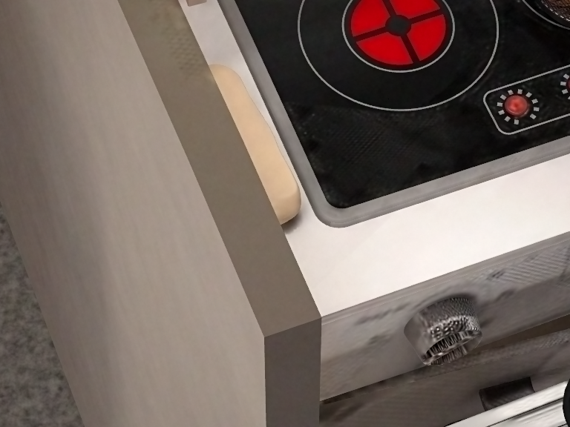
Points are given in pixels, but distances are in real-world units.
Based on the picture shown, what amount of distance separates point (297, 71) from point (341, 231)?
9.8 centimetres

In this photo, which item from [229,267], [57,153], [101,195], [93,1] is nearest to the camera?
[229,267]

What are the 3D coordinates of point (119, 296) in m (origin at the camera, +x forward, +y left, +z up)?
(1.409, 0.103, -0.051)

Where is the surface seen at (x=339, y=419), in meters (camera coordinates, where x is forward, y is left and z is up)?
(1.262, -0.030, -0.115)

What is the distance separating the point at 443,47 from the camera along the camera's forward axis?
47.63 inches

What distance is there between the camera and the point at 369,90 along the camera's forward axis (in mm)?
1196

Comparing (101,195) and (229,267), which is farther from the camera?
(101,195)

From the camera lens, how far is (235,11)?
48.10 inches

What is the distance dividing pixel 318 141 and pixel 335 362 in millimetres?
119

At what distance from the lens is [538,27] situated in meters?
1.216

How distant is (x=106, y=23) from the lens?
3.707 feet

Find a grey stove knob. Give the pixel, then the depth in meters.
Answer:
[451,330], 1.179 meters

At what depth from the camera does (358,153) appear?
3.860ft

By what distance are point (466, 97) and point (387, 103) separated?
0.042m

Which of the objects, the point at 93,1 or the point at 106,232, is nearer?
the point at 93,1

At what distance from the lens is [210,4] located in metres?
1.230

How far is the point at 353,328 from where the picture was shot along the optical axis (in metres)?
1.174

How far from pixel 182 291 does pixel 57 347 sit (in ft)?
2.312
